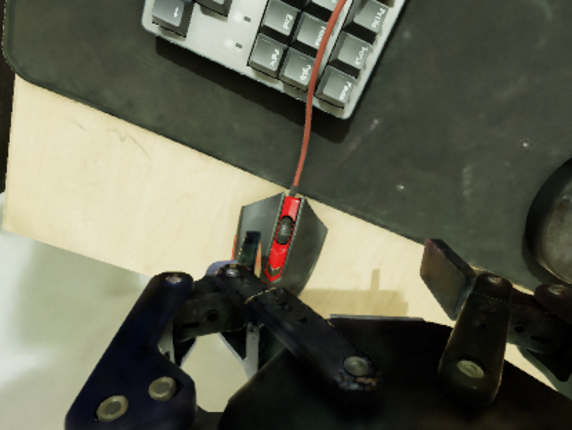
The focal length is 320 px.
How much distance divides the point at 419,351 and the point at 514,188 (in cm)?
22.4

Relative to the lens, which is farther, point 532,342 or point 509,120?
point 509,120

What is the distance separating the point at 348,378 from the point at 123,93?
224 mm

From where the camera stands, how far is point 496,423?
0.217 ft

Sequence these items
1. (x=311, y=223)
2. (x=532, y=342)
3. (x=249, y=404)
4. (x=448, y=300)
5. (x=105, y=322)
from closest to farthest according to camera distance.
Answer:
(x=249, y=404) < (x=532, y=342) < (x=448, y=300) < (x=311, y=223) < (x=105, y=322)

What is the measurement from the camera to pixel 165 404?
6.6 centimetres

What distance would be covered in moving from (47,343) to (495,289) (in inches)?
25.90

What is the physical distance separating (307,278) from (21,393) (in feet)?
1.606

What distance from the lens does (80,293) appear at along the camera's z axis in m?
0.651

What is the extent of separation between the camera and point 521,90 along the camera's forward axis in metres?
0.220

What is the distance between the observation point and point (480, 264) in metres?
0.276

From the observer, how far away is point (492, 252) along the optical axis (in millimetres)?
271

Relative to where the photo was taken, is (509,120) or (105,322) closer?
(509,120)

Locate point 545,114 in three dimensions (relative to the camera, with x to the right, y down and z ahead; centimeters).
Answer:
(18.3, -7.1, 22.6)

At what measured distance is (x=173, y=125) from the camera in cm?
22.7

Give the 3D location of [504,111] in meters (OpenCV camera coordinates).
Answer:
(0.154, -0.073, 0.225)

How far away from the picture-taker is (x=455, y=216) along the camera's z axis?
0.257 meters
